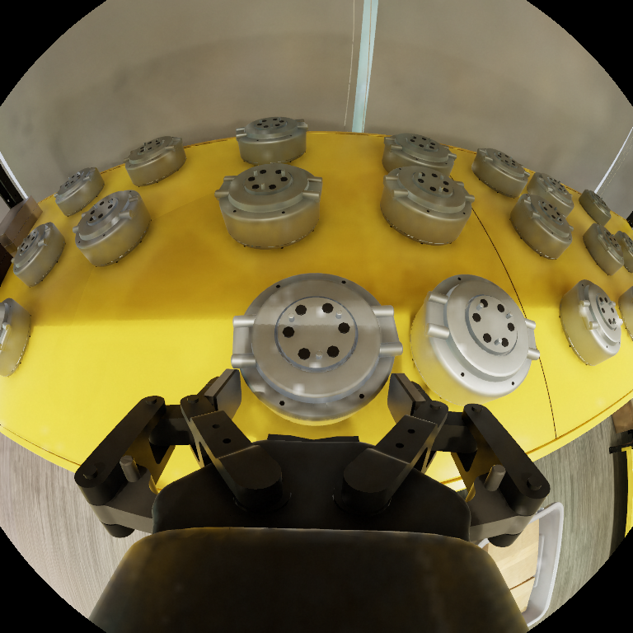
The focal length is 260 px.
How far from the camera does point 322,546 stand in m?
0.02

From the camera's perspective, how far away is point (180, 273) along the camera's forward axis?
21.6 centimetres

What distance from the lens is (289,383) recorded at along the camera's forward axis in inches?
5.07

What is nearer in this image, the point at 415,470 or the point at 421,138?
the point at 415,470

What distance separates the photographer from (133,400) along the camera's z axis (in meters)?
0.16

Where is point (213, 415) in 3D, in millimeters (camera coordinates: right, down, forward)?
(-35, 34, 79)

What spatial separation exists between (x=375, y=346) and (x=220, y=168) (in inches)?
12.48

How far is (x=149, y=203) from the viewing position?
27.0 cm

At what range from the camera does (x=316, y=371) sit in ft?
0.44

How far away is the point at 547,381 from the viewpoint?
170mm

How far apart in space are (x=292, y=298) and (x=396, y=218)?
0.15 meters

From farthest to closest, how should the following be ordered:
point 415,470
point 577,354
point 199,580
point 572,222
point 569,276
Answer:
point 572,222
point 569,276
point 577,354
point 415,470
point 199,580

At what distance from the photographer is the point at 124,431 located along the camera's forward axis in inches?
2.66

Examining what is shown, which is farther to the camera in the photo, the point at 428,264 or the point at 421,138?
the point at 421,138

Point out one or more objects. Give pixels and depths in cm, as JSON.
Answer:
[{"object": "plastic box", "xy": [536, 515], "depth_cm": 45.7}, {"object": "grey metal cylinder", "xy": [325, 340], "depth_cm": 13.8}]

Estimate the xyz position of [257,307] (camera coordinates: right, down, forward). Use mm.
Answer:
(-36, -5, 156)

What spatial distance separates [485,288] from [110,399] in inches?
11.81

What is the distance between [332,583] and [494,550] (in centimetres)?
107.2
